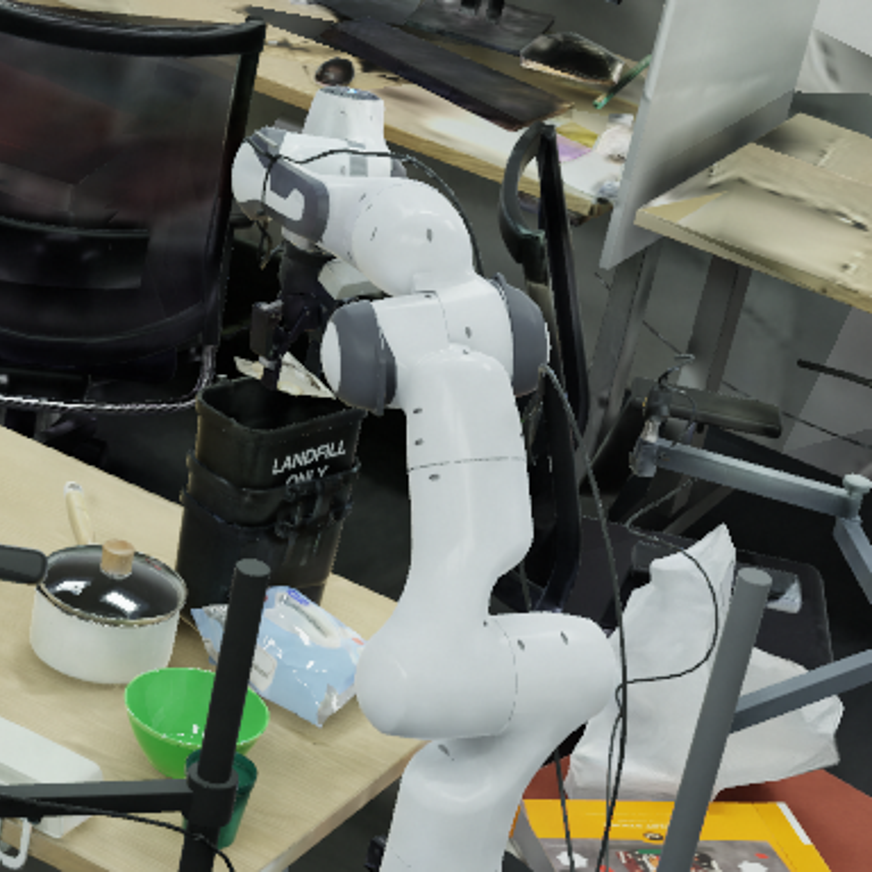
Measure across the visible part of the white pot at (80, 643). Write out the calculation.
Actual span ≈ 16.2 cm
Edge pixels: (29, 628), (172, 653)
Apparent span = √((172 − 29)² + (653 − 628)²) = 145 px
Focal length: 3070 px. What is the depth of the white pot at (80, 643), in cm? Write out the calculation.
Distance = focal length × actual span ÷ apparent span = 3070 × 16.2 ÷ 145 = 343.0 cm
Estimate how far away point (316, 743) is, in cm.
338.2
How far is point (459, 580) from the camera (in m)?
2.783
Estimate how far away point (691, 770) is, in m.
2.918
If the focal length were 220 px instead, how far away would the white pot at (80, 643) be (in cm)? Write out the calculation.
Distance = focal length × actual span ÷ apparent span = 220 × 16.2 ÷ 145 = 24.6 cm
